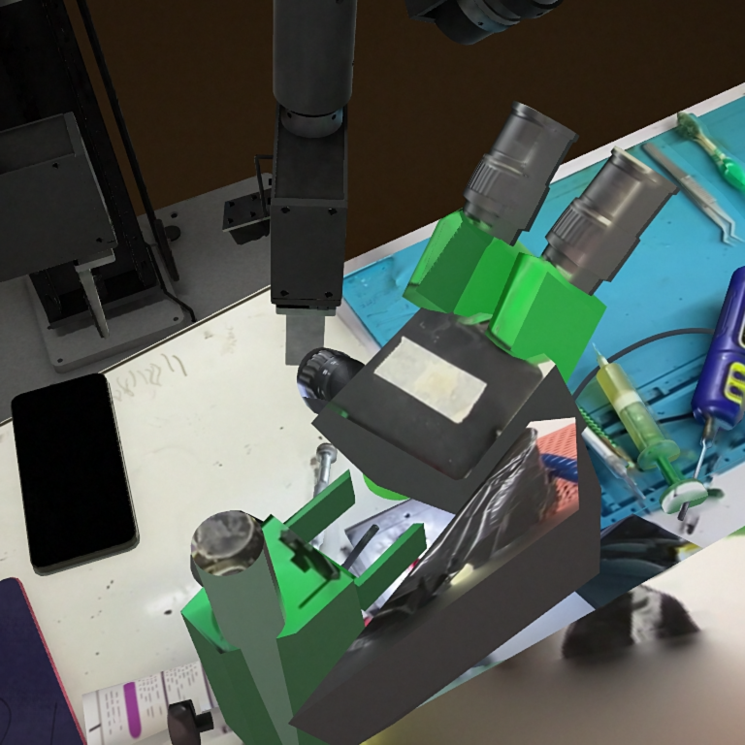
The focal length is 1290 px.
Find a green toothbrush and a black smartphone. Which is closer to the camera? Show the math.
Green toothbrush: pixel (736, 164), depth ≈ 106.3 cm
Black smartphone: pixel (74, 497), depth ≈ 91.9 cm
Depths: 91.9 < 106.3
Closer: black smartphone
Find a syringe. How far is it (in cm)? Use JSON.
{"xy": [628, 402], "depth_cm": 90.8}
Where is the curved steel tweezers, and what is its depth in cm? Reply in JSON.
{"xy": [721, 210], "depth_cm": 104.0}
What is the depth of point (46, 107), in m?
1.392
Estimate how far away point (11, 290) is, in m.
1.678
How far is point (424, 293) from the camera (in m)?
0.666
